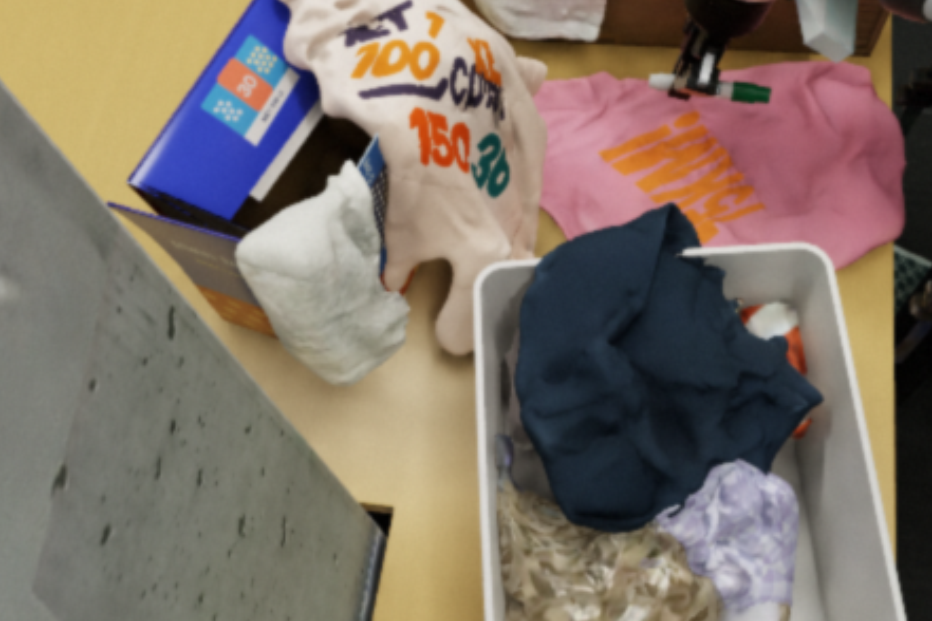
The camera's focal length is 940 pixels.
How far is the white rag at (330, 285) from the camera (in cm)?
74.5
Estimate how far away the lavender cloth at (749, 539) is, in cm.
73.9
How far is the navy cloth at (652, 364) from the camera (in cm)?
74.5
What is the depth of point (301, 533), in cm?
64.4
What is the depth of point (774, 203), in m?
0.96
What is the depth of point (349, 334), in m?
0.76
